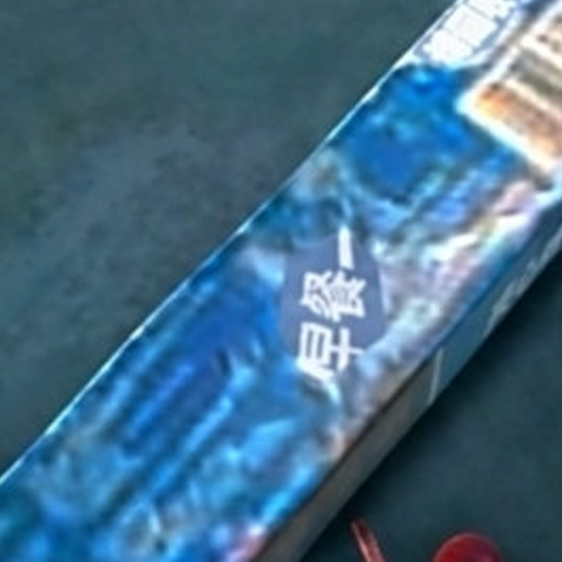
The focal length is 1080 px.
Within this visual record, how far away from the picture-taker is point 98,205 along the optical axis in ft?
0.93

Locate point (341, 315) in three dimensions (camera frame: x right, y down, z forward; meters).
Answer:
(0.012, 0.007, 0.215)

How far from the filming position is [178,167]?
28.7 cm

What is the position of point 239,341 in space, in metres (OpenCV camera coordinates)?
(-0.008, 0.012, 0.214)

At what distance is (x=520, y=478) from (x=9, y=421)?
0.12 meters

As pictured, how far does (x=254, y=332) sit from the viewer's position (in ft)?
0.70

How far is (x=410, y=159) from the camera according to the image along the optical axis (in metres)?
0.23

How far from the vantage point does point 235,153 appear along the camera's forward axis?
28.8cm

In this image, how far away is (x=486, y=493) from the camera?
0.25 metres

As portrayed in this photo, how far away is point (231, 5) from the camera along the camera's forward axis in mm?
305

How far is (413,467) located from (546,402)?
37 millimetres

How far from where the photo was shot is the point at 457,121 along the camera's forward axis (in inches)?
9.04

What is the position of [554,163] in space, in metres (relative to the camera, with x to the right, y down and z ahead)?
(0.057, -0.024, 0.225)

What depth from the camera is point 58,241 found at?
281 mm
